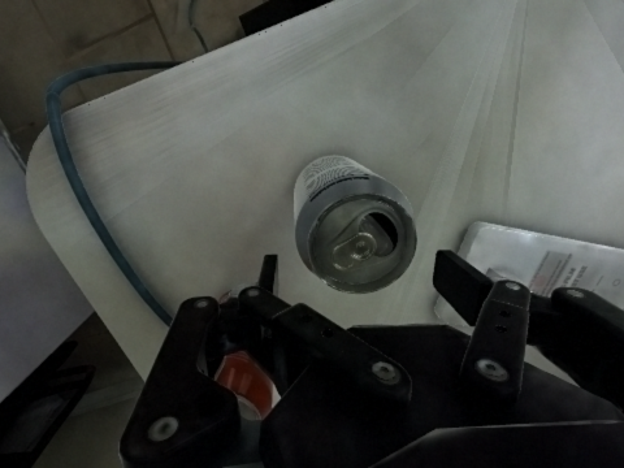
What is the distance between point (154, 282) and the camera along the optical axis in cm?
28.0

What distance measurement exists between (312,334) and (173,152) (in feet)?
0.72

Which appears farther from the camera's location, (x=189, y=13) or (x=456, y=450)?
(x=189, y=13)

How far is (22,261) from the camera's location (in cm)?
75.7

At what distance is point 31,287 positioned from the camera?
75.9cm

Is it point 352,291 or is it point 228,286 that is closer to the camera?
point 352,291

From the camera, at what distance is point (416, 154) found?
10.03 inches

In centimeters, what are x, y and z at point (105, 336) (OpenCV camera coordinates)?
(-86.8, 42.8, 117.4)

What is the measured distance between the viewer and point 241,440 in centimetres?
6.7

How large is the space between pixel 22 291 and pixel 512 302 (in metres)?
1.06

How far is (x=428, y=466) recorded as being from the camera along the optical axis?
0.04 metres

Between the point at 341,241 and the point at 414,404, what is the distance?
0.09m

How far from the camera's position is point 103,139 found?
9.12 inches

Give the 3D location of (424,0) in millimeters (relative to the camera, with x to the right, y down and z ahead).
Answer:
(80, -168, 217)

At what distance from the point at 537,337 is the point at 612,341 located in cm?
2.3

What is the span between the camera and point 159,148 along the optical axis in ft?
0.78

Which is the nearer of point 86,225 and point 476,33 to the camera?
point 476,33

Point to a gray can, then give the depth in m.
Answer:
(339, 225), 0.144 m
